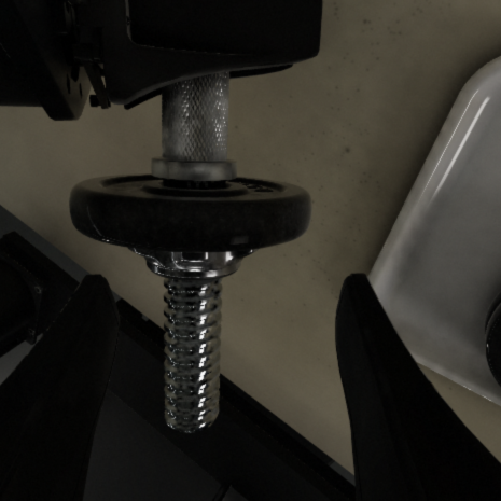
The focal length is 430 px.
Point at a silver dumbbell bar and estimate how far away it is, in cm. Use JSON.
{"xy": [190, 413], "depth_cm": 18.3}
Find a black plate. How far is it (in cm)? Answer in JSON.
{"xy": [217, 219], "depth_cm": 13.0}
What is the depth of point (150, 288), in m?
0.411
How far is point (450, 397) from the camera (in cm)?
31.2
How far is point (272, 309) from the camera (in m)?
0.354
